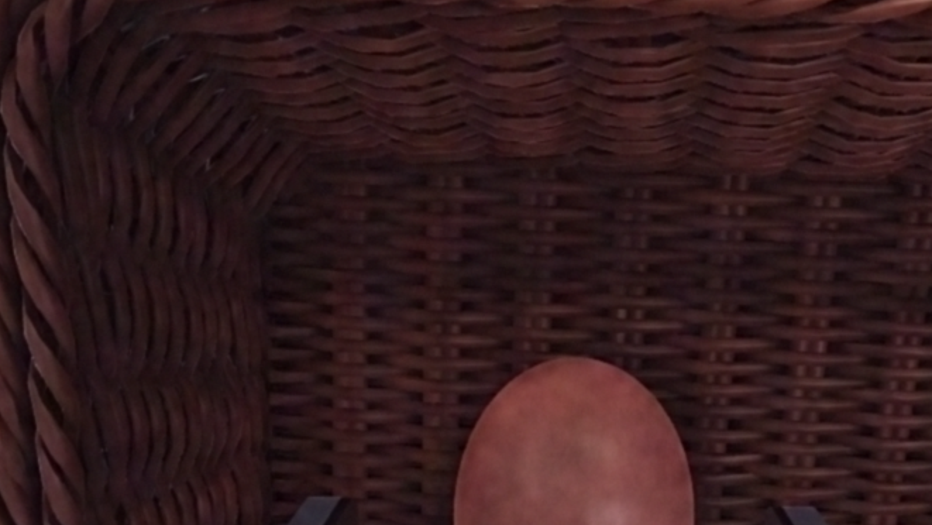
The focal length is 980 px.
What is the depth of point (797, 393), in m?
0.195
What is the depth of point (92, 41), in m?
0.141
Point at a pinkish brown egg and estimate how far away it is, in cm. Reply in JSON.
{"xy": [609, 501], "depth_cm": 15.7}
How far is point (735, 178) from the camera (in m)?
0.187
